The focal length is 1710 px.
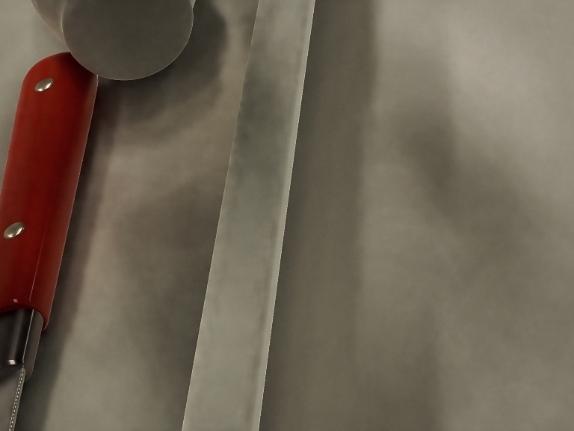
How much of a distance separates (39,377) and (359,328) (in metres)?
0.060

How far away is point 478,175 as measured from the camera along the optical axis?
1.035 ft

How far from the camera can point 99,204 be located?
1.139 ft

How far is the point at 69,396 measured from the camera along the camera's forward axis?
0.303 metres

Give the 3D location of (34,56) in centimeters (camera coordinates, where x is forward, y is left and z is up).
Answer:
(40.8, 6.0, 3.8)

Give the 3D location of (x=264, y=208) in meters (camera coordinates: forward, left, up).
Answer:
(0.280, 0.004, 0.001)

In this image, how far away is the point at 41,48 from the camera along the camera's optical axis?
410 mm

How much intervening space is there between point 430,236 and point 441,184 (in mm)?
14

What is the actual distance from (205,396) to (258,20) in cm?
10.3

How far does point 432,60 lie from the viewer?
35.1 centimetres

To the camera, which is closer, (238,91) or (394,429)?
(394,429)

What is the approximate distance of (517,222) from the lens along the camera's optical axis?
0.988ft

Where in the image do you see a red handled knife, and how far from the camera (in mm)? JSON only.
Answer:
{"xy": [10, 301], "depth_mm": 316}

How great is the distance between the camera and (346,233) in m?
0.318

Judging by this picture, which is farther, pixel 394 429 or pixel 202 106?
pixel 202 106

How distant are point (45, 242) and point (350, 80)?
74mm

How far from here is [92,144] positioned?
0.366 metres
